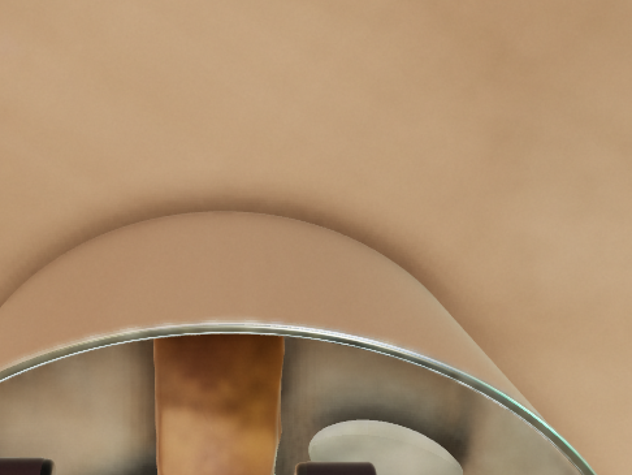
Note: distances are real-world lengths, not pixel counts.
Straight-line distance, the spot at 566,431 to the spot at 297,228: 41 mm.
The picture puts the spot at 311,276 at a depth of 126 mm.
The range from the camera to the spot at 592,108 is 141 mm.
